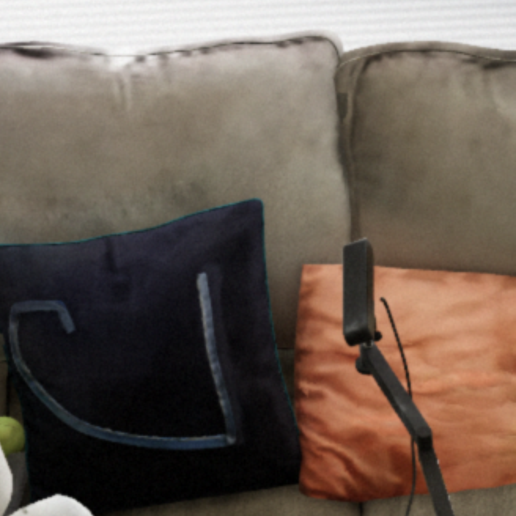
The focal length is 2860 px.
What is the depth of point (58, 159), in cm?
418.7
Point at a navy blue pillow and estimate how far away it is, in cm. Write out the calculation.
Location: (197, 378)
Edge pixels: (116, 232), (160, 504)
Size in pixels = sqrt((160 - 116)^2 + (504 - 232)^2) = 276 px
True size: about 39.6 cm
Distance = focal length * true size / size in pixels = 2860 * 39.6 / 276 = 410.3 cm
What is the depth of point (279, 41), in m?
4.16
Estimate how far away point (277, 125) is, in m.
4.14
